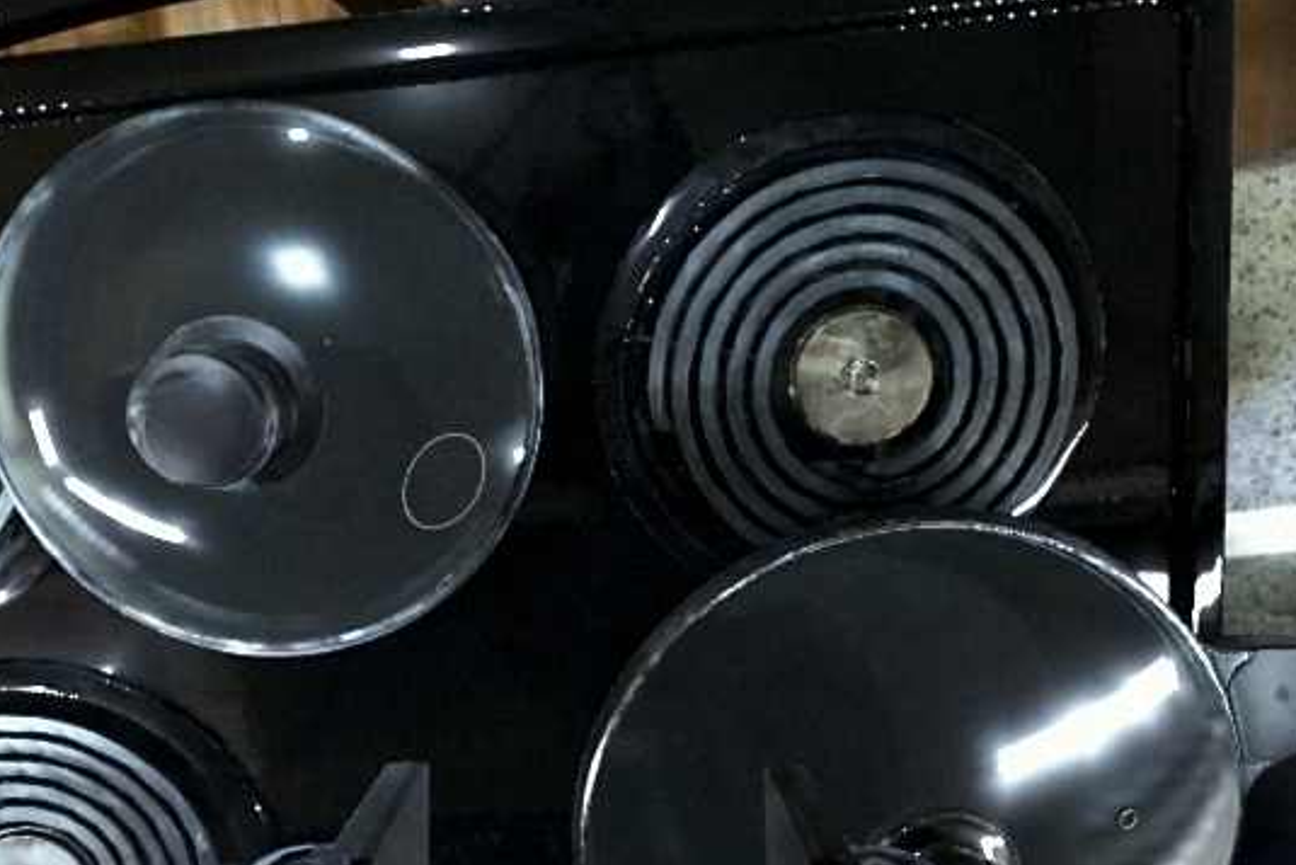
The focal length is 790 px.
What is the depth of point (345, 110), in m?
0.339
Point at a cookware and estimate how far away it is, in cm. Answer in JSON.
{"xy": [308, 282], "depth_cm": 25.0}
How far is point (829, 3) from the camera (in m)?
0.326
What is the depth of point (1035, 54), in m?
0.339
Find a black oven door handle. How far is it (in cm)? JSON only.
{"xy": [66, 10], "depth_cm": 39.0}
